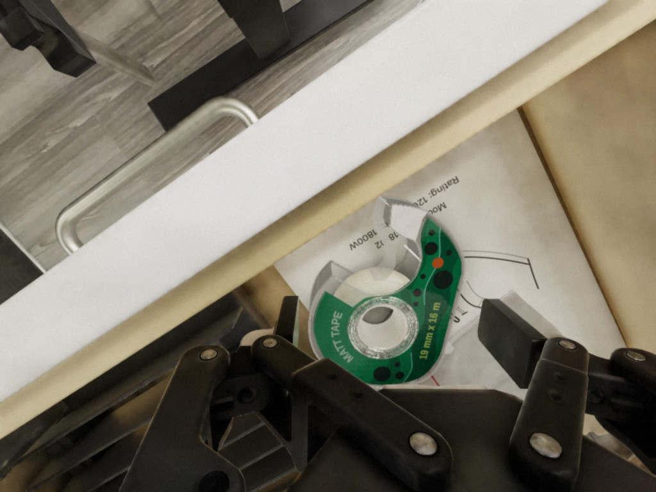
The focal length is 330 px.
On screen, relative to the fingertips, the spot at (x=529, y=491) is lower.
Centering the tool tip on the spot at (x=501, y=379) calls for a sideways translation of 8 centimeters right.
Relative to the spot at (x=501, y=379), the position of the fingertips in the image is higher.
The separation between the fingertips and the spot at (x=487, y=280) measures 6 centimeters.
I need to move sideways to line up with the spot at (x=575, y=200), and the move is 10 centimeters right.
